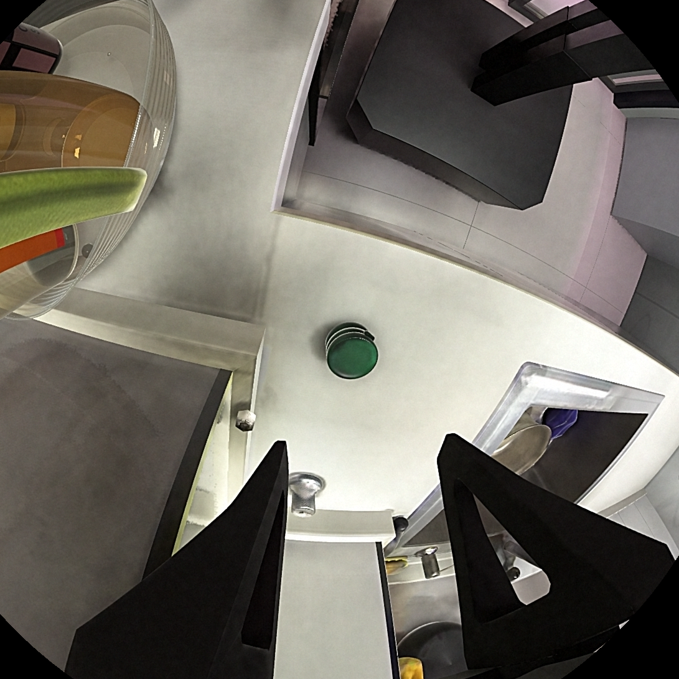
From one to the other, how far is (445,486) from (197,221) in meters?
0.193

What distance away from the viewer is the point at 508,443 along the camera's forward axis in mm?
602

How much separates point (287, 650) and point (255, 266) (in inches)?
14.06

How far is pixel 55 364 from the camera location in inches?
4.55

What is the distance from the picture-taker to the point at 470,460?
0.232 ft

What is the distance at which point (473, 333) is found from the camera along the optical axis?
221 millimetres

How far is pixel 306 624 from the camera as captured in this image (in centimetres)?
20.2

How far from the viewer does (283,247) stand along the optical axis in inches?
6.97

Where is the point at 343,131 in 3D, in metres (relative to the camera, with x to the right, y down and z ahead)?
(0.025, -0.647, 0.758)

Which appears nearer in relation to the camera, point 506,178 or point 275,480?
point 275,480

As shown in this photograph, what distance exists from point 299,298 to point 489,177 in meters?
0.731

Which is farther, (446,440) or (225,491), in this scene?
(225,491)

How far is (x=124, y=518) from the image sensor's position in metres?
0.073

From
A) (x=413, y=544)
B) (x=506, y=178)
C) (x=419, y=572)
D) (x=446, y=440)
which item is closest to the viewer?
(x=446, y=440)

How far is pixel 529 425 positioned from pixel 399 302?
1.517 ft

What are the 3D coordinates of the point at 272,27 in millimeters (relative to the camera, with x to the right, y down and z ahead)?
(-36, -192, 103)

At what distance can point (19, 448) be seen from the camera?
0.219ft
